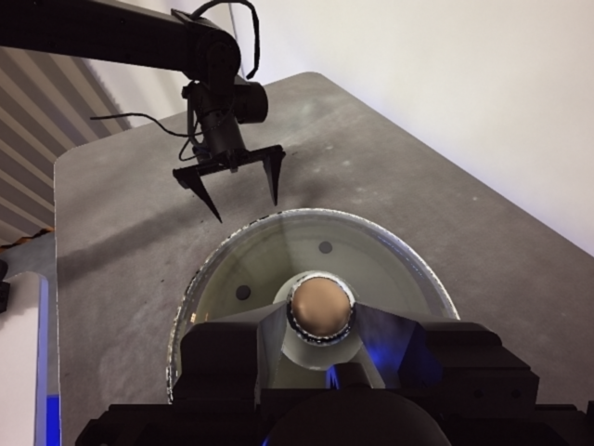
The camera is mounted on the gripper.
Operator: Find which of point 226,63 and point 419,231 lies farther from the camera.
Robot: point 419,231
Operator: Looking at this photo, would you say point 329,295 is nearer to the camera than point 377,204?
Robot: yes
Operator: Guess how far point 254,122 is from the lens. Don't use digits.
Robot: four hundred five millimetres
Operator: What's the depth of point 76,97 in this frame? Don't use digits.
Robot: one thousand eight millimetres
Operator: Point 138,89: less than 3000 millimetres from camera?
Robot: yes
